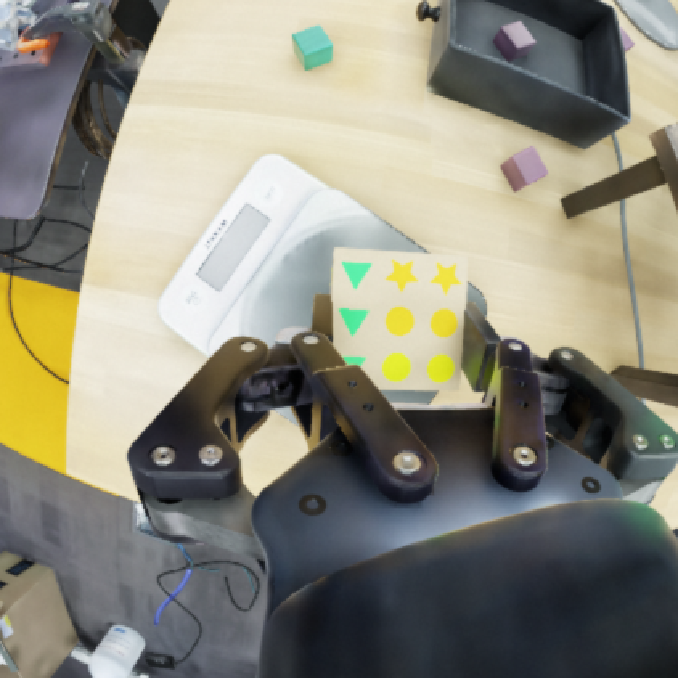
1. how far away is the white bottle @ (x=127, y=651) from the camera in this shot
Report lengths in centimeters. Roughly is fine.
Maybe 97cm.
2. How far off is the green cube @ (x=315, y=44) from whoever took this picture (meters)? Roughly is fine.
The green cube @ (x=315, y=44) sits about 0.24m away.
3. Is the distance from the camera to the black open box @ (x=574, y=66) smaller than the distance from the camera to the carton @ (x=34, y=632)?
yes
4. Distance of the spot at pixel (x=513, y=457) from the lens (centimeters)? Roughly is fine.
It's about 8cm away.
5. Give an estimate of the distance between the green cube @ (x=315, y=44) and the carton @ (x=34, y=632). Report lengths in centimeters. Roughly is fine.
That's roughly 179cm.
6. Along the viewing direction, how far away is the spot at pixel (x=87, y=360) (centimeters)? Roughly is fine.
Its depth is about 28cm.
